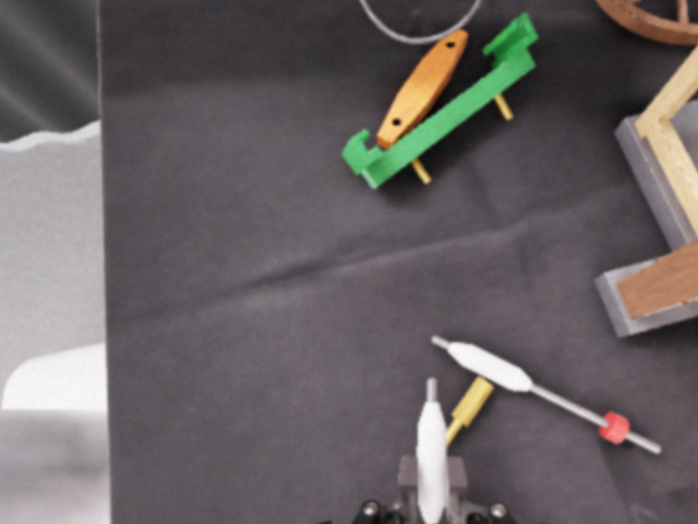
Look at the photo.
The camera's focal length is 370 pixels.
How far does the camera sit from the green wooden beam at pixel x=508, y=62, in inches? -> Approximately 9.5 inches
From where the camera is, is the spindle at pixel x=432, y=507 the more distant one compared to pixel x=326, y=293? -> Nope
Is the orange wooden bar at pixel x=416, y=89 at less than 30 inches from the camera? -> Yep
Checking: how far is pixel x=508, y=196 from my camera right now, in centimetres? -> Approximately 23.5 centimetres
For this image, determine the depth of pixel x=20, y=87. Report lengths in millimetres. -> Approximately 1163 millimetres
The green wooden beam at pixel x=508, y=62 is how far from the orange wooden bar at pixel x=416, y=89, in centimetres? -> Approximately 6.3 centimetres
